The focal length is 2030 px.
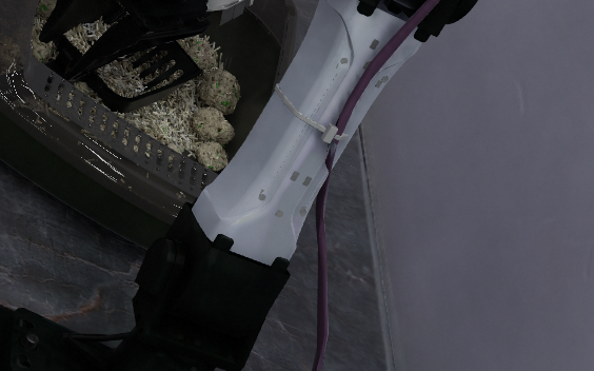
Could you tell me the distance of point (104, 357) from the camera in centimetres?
142.3

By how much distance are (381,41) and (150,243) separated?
32.7 cm

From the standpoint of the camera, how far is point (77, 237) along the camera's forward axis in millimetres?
1552

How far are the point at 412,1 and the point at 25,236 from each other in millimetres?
370

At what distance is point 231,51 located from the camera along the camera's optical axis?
6.022 ft

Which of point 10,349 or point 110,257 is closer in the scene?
point 10,349

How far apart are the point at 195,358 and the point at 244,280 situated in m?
0.07

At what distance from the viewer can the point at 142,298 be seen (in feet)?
4.56

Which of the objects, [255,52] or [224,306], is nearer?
[224,306]

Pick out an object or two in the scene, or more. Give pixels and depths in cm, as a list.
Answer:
- black litter scoop [70,52]: 164.3 cm

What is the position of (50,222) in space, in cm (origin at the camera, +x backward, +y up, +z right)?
(-154.4, -2.8, -18.8)

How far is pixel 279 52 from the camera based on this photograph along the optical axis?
181.4 cm

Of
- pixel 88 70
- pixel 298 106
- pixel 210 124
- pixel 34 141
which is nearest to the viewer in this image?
pixel 298 106

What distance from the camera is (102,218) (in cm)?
155.7

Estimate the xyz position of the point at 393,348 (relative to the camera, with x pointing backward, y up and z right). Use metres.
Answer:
(-1.780, -0.142, 0.084)

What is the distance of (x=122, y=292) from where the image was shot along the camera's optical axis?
1.54m

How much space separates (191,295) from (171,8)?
320mm

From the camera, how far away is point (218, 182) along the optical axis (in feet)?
4.54
